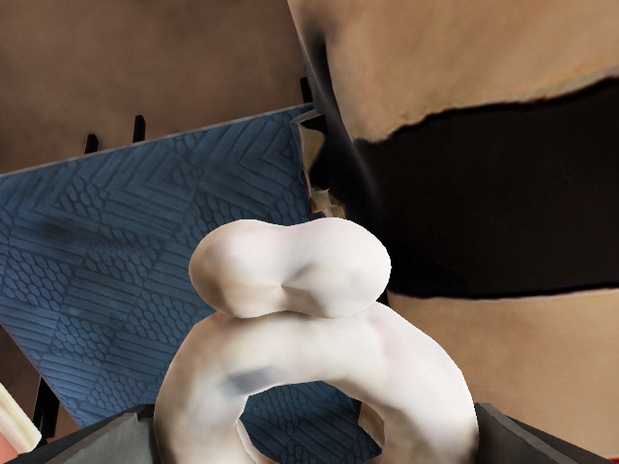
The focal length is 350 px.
camera-to-cream ring @ column 247, row 272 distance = 5 cm
camera-to-point at column 119, row 191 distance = 30 cm
camera-to-point at column 357, row 130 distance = 17 cm
camera-to-point at column 63, row 153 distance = 71 cm
camera-to-point at column 204, row 445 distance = 6 cm
camera-to-point at column 84, row 148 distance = 69 cm
the point at column 207, row 320 observed depth = 6 cm
